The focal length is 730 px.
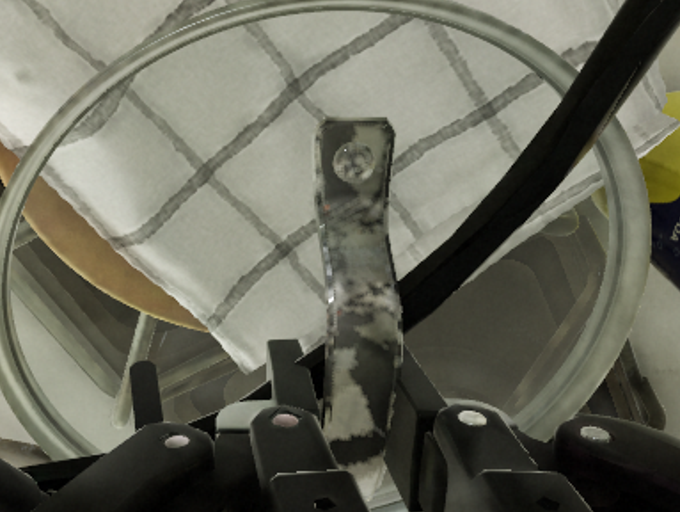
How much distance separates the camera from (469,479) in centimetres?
11.2

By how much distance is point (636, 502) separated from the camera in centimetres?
13.0

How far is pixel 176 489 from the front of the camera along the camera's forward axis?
107 mm

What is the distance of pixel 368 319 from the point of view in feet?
0.475

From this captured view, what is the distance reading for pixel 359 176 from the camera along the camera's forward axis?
0.151 m

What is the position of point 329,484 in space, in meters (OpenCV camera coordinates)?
(-0.002, 0.031, 0.098)

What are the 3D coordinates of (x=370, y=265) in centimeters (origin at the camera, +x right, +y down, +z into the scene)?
(0.5, 0.2, 14.9)

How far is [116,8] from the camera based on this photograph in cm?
18.4

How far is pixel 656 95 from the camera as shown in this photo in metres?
0.231

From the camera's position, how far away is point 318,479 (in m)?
0.099

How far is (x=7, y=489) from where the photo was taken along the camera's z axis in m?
0.125

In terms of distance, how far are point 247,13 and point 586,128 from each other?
0.210 ft

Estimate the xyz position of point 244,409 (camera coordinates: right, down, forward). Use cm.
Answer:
(-1.9, 2.9, 13.7)
